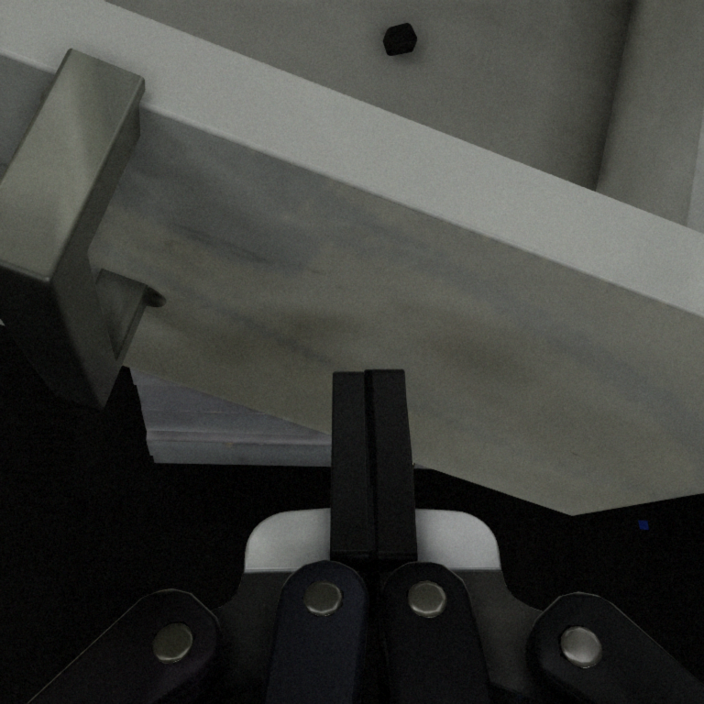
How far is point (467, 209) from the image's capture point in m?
0.118

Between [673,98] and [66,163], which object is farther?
[673,98]

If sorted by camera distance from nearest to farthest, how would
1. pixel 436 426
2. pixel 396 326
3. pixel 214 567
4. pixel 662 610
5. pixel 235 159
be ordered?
pixel 235 159
pixel 396 326
pixel 436 426
pixel 214 567
pixel 662 610

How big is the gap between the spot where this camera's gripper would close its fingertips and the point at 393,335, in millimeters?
33

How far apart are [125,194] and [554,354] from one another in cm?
9.0

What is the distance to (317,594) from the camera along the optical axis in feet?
0.315

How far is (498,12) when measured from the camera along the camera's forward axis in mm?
304

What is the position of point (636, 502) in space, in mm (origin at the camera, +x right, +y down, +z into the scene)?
(91, 48, 237)

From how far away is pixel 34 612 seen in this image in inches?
52.66

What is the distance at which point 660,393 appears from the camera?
15.4cm

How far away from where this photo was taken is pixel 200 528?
4.737 feet

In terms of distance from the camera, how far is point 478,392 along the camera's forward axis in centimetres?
18.5

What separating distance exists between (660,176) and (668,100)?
0.033 m

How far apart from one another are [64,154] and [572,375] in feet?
0.355

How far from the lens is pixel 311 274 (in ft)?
0.488

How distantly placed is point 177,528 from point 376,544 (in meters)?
1.410

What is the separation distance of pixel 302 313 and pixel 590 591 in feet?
5.183

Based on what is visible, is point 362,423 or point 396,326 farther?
point 396,326

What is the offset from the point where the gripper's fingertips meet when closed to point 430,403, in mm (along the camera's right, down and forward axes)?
(19, 4, 66)

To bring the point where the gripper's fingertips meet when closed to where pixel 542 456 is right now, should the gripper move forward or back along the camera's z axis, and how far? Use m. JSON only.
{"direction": "forward", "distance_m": 0.082}

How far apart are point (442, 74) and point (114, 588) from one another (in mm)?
1310

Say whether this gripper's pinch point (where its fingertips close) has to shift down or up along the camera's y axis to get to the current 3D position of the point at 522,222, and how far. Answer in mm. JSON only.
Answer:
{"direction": "up", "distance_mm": 31}

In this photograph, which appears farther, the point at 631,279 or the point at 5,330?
the point at 5,330

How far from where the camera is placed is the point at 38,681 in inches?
51.39

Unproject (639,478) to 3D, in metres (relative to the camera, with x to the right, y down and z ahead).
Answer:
(0.083, 0.037, 0.213)

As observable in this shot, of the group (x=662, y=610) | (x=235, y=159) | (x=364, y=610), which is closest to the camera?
(x=364, y=610)

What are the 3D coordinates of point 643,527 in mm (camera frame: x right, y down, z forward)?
(647, 389, 1640)
